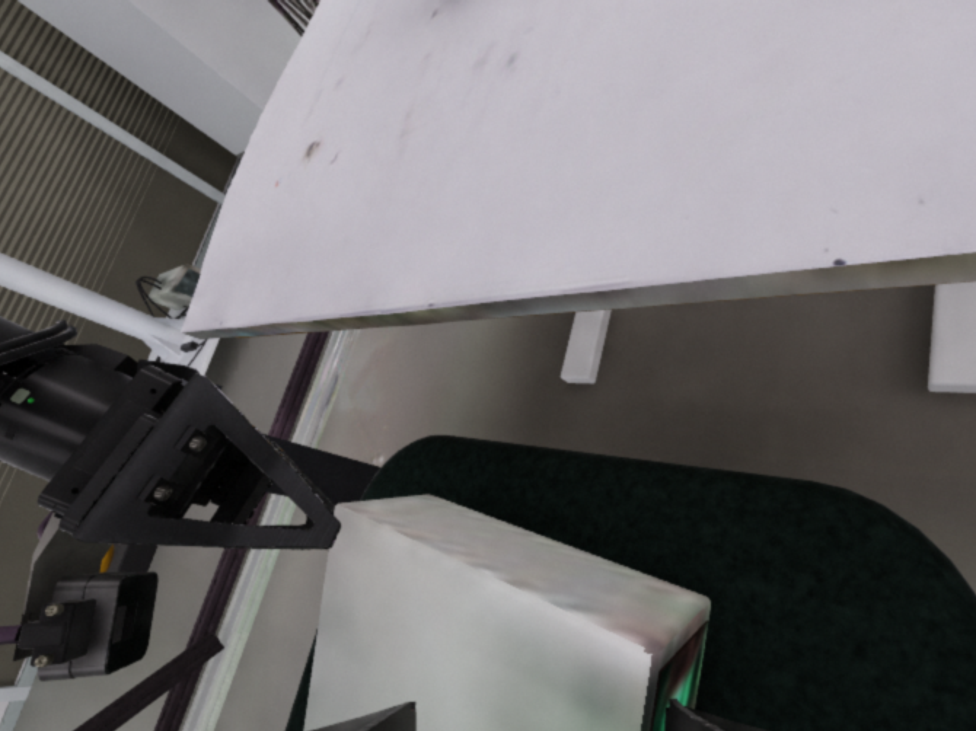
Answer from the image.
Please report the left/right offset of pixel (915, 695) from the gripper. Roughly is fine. The left/right displacement of pixel (915, 695) relative to the tool tip is 6 inches right.
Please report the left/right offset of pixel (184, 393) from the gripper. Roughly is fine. The left/right displacement of pixel (184, 393) relative to the tool tip is 5 inches left.
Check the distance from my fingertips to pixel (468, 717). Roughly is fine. The distance separating pixel (468, 717) from the fingertips is 2 inches.
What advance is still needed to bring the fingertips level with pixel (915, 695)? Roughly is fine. Depth-wise, along the approach, pixel (915, 695) lies in front of the fingers by 1 inch.
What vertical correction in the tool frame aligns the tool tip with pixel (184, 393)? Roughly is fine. According to the wrist camera, pixel (184, 393) sits relative to the claw's center line at 5 inches up.
